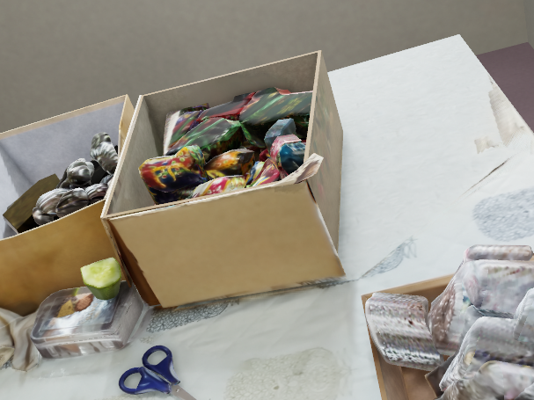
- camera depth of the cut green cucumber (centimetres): 83.1
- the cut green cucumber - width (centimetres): 4.4
